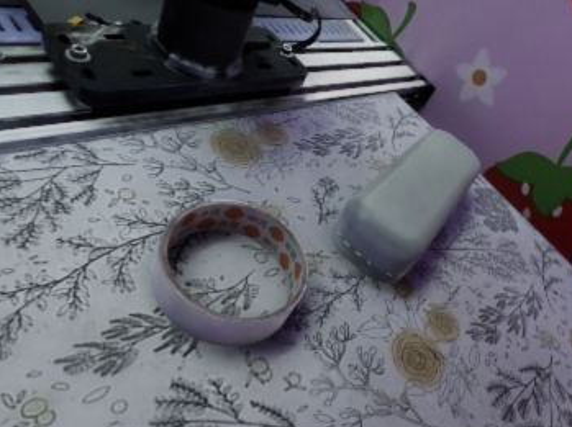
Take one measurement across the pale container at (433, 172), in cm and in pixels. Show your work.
Physical size ≈ 6.1 cm
Edges: (376, 176), (438, 230)
Size in pixels = √((438 − 376)² + (230 − 176)²) = 82 px
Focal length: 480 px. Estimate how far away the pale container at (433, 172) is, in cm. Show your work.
Distance from the camera = focal length × physical size ÷ size in pixels = 480 × 6.1 ÷ 82 = 35.7 cm
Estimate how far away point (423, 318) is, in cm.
33.6
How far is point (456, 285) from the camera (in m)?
0.38
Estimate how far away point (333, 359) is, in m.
0.28
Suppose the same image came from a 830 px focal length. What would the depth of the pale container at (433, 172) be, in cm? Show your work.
Distance from the camera = focal length × physical size ÷ size in pixels = 830 × 6.1 ÷ 82 = 61.7 cm
